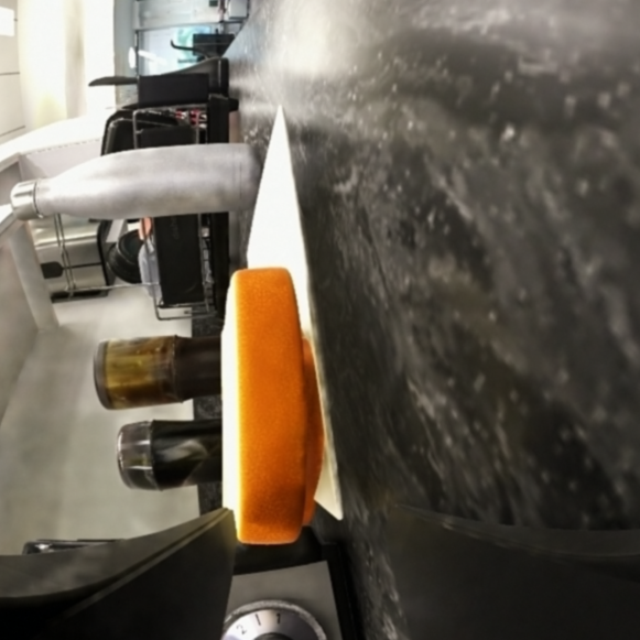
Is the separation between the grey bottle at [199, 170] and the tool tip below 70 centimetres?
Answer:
Yes.
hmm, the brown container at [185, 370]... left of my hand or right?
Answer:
Left.
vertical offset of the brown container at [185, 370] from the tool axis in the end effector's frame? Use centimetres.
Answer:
13.2 centimetres down.
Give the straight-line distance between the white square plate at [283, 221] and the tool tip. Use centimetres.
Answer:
Approx. 16.5 centimetres.
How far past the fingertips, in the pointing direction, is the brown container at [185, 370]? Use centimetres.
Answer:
Approx. 31.5 centimetres.
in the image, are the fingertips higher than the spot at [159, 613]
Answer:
Yes.
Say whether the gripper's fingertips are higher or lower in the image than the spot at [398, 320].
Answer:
Lower.
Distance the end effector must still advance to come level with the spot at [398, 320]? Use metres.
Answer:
Approx. 0.039 metres.
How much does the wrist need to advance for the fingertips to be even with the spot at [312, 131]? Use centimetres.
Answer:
Approx. 13.5 centimetres.
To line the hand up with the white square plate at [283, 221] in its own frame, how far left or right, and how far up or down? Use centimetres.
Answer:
0.9 centimetres to the left and 5.4 centimetres up.
